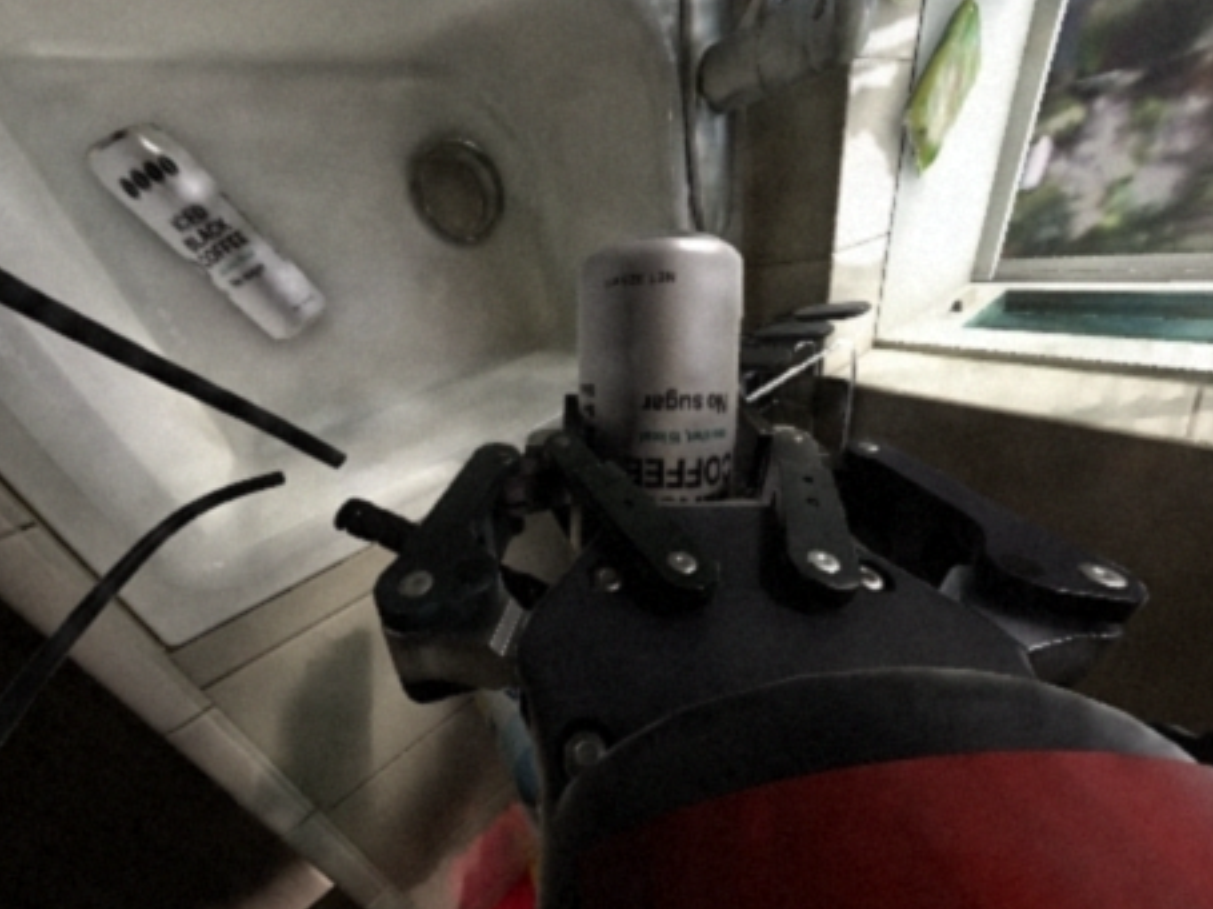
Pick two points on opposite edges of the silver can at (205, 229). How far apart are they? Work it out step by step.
Real size ≈ 5.7 cm
Edges: (183, 255), (233, 200)
Size in the image = √((233 - 183)² + (255 - 200)²) = 74 px
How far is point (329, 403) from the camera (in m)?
0.420
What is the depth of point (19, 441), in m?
0.181
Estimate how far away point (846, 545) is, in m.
0.074
